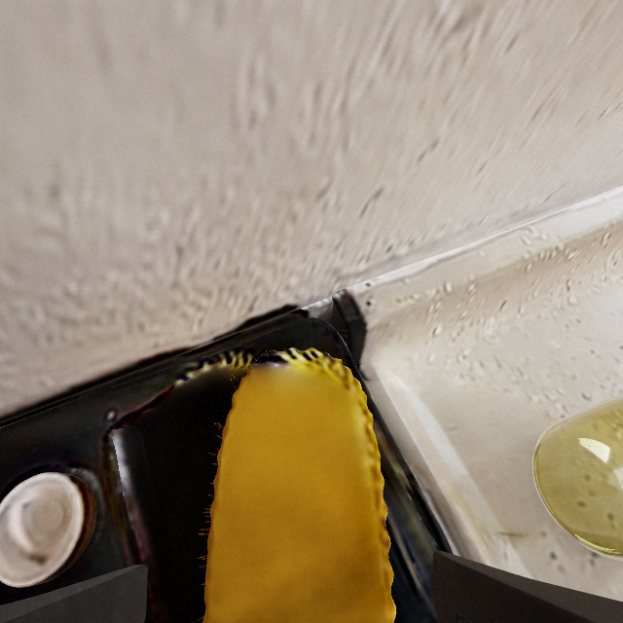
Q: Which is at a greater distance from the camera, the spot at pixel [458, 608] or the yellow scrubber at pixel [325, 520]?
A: The yellow scrubber at pixel [325, 520].
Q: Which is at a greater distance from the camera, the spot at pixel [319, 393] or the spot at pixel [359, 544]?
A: The spot at pixel [319, 393].
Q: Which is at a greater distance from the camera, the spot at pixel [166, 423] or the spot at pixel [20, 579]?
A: The spot at pixel [166, 423].
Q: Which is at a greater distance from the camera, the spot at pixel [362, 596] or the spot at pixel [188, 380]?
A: The spot at pixel [188, 380].
